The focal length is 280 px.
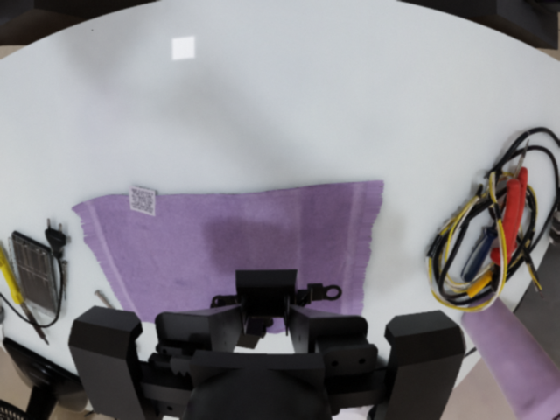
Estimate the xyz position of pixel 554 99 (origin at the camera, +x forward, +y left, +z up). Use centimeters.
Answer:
(22.2, -37.0, 14.9)

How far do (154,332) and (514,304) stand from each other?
0.668 meters

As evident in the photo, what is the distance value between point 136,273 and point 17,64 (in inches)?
10.77

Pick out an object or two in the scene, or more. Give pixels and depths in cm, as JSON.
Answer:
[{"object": "blue handled screwdriver", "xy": [474, 268], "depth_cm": 30.8}, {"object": "yellow soldering iron", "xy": [18, 301], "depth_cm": 27.7}, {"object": "screwdriver set case", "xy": [41, 284], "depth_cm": 27.1}]

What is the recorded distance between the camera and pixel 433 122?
9.26 inches

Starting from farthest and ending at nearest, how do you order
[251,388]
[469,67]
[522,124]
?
[522,124] > [469,67] > [251,388]

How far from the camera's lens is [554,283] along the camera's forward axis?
0.399 metres

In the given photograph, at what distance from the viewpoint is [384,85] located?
21.7 cm

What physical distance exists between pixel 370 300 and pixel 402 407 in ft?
0.834

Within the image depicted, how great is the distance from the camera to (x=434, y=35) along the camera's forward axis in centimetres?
19.5

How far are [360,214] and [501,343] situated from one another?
12.35 inches

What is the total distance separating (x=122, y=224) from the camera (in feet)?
0.839

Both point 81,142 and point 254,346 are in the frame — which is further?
point 254,346

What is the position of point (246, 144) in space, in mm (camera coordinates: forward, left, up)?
(234, 29, 56)

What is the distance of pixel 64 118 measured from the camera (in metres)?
0.202

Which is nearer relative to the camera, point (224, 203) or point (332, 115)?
point (332, 115)

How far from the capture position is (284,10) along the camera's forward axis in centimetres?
18.4

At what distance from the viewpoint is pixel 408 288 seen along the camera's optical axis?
0.334 metres
